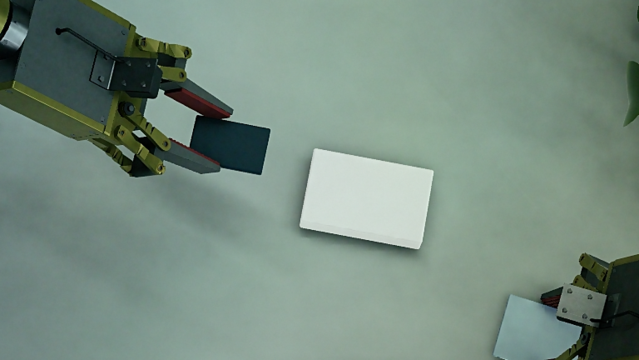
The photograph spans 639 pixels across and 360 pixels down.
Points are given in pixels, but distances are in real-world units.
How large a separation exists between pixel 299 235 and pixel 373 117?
127mm

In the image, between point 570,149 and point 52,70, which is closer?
point 52,70

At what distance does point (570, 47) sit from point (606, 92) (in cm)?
5.3

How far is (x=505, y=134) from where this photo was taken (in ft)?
4.564

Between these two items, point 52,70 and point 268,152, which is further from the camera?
point 268,152

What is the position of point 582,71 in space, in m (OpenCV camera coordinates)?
(0.237, -0.098, 1.413)

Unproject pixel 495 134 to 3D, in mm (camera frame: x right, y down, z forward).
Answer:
(156, -40, 1391)

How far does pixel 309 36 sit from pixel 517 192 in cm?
23.3

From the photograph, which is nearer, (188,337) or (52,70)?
(52,70)

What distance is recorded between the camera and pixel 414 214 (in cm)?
134.0

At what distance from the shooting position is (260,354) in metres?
1.322

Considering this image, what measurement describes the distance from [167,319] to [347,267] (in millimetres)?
160

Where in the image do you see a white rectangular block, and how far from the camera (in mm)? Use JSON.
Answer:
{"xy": [383, 205], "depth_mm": 1341}

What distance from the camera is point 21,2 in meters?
1.139

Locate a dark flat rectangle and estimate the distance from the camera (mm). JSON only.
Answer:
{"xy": [245, 157], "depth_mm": 1274}

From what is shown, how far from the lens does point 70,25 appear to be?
3.769 ft

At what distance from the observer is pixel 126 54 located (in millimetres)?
1187

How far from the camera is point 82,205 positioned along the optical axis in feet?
4.437

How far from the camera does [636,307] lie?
116.9 centimetres
